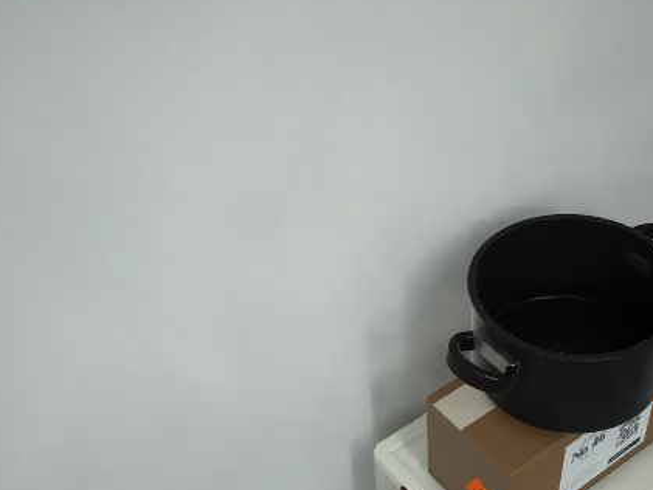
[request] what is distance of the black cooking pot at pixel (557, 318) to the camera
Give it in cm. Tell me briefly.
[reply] It's 130.8 cm away.
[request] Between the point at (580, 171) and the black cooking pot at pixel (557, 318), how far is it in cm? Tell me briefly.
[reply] It's about 20.8 cm.
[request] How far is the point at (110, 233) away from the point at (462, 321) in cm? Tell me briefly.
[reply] About 57.8 cm, straight-line.
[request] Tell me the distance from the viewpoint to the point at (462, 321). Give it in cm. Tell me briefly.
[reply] Maybe 141.9 cm.
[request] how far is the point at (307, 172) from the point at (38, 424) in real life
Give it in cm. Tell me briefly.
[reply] About 40.0 cm.
